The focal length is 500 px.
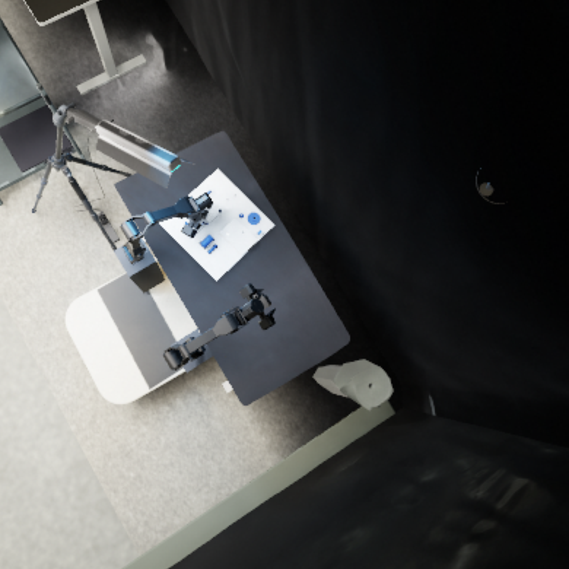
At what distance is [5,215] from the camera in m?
2.992

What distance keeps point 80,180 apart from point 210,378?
4.920 feet

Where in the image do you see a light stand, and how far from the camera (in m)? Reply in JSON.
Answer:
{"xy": [133, 149], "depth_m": 1.523}

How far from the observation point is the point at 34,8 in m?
2.356

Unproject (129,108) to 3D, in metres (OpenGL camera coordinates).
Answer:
(-1.030, 1.166, -3.213)

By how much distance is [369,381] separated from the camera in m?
2.500

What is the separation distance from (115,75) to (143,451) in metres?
2.398

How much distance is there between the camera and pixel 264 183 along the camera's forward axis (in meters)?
3.284

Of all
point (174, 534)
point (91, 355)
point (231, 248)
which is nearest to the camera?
point (231, 248)

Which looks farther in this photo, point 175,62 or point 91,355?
point 175,62

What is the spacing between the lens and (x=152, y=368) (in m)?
2.720

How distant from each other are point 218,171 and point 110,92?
1415mm

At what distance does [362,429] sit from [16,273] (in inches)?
90.95

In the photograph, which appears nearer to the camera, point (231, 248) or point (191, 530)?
point (231, 248)

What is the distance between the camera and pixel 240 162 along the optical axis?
237.3 centimetres

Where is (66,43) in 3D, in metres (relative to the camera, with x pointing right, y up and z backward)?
(-1.465, 1.622, -3.212)

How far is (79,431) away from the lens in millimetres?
2888

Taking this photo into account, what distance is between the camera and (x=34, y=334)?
2.921 metres
